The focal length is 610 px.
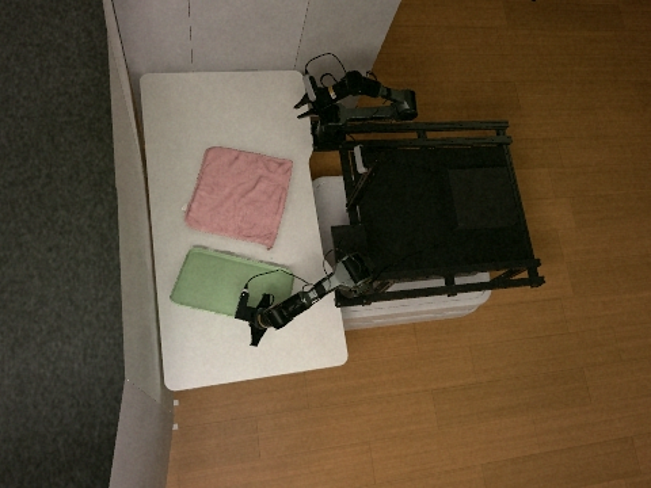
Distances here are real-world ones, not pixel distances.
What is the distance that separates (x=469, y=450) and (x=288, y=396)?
2.999ft

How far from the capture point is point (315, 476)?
107.71 inches

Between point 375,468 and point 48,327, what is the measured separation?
158.1 centimetres

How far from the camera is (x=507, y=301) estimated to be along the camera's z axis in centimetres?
314.6

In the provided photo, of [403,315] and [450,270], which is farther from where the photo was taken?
[403,315]

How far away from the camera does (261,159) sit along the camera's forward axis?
2.30 m

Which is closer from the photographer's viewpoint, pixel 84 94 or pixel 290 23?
pixel 290 23

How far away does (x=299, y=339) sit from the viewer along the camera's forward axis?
215.0 cm

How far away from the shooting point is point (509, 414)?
2969 millimetres

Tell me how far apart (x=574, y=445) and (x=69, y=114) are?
9.763ft

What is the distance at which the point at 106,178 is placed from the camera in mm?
2974

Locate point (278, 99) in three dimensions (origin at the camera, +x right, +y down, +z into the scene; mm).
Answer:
(-182, -569, 2416)

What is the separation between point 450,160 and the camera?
8.026 feet

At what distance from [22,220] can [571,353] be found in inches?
108.70

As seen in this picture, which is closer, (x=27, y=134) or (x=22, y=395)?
(x=22, y=395)

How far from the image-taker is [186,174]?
2260 millimetres

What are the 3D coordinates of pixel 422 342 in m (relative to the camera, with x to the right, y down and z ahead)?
(0.484, 0.490, 3.003)
